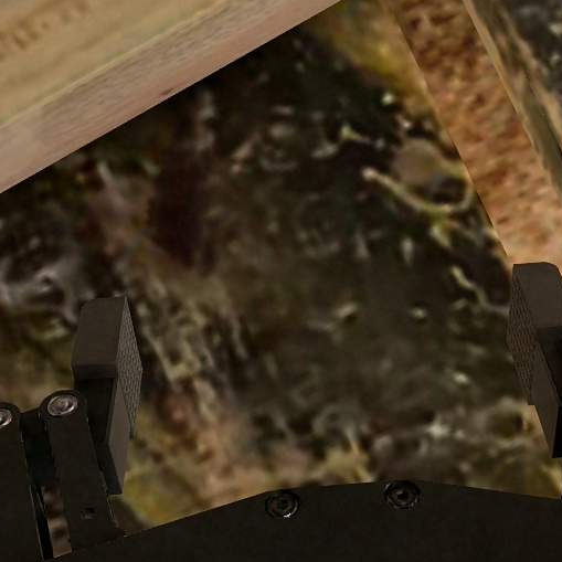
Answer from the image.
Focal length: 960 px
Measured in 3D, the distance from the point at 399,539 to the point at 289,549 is 1.4 cm.
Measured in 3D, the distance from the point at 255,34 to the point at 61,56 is 6.3 cm.
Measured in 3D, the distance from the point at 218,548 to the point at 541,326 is 6.8 cm.
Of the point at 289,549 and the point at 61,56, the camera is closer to the point at 289,549.
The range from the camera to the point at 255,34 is 28.9 cm.
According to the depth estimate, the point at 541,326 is 15.9 cm from the camera.
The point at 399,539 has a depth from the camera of 12.3 cm.
